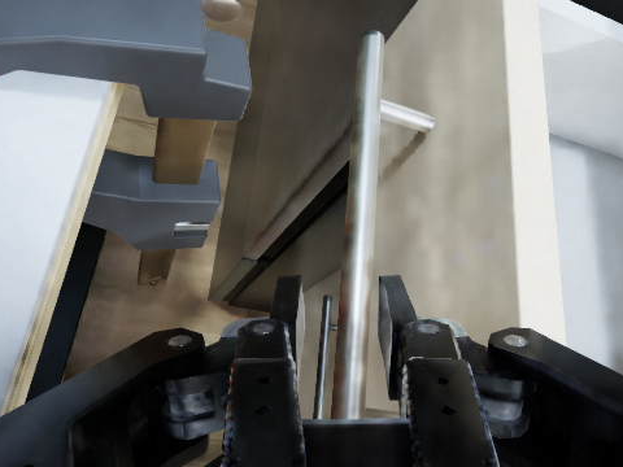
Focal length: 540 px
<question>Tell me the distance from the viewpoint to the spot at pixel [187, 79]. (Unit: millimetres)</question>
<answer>149 millimetres.</answer>
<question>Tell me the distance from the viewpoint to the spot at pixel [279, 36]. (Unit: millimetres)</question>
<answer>819 millimetres.</answer>
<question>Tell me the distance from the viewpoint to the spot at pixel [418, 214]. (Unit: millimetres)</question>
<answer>239 millimetres.</answer>
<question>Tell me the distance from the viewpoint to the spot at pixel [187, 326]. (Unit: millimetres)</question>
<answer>942 millimetres.</answer>
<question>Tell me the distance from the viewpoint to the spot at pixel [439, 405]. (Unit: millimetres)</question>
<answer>87 millimetres.</answer>
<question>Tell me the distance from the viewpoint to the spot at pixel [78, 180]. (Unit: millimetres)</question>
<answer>141 millimetres.</answer>
